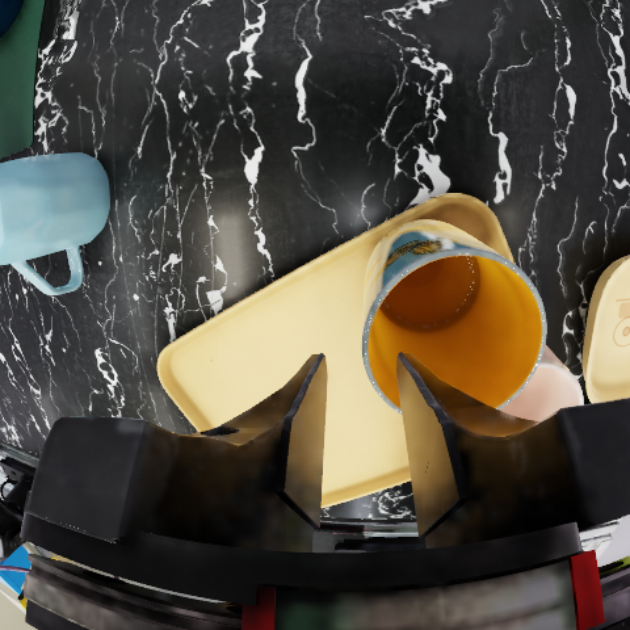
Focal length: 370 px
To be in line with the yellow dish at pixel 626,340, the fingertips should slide 25.1 cm right.
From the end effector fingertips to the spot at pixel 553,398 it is 17.4 cm.
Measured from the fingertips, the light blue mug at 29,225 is 23.1 cm away.
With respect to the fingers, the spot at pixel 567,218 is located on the right.
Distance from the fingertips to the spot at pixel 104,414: 35.8 cm.
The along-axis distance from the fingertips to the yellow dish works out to 7.0 cm.
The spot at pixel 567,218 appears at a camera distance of 23.9 cm.
